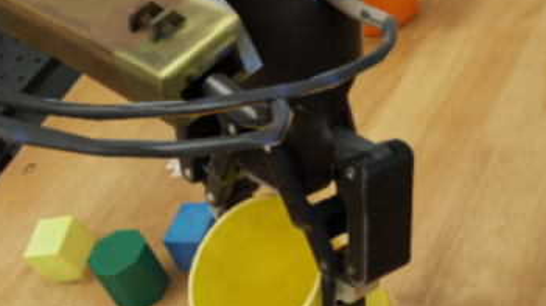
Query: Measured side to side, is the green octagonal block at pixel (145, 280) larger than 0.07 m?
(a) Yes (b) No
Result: b
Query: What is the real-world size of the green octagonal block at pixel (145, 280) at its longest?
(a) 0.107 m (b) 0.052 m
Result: b
